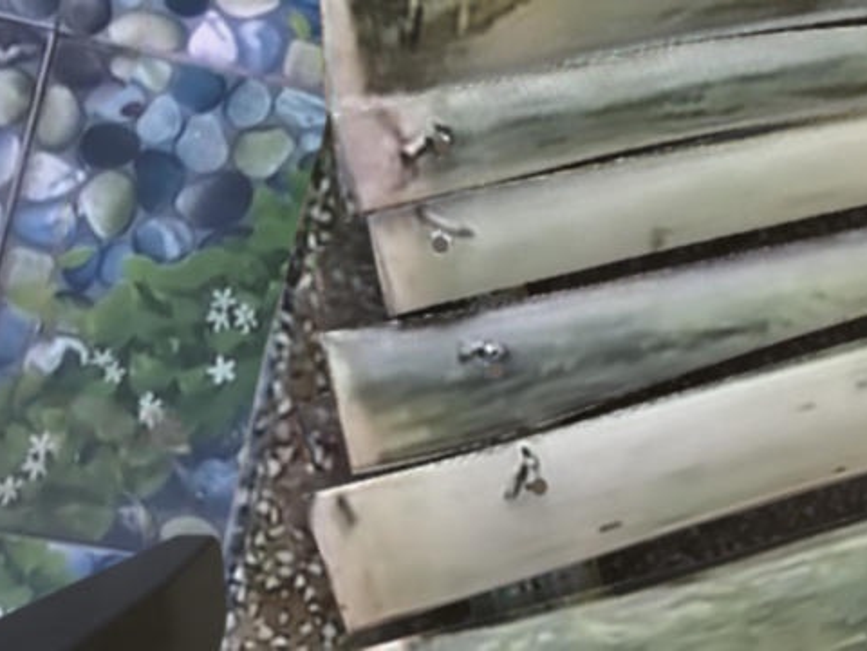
Should the hand be moved left or right to match up with pixel [546, 632]?
left

Should the hand be moved left or right to match up with pixel [748, 277]?
right

Should the hand be moved left or right to match up with pixel [721, 98]?
right

How much farther forward along the gripper's pointing direction is pixel [721, 98] than the fingertips in cm?
18.8

Forward distance along the gripper's axis, fingertips to pixel [748, 277] in cm?
17.5

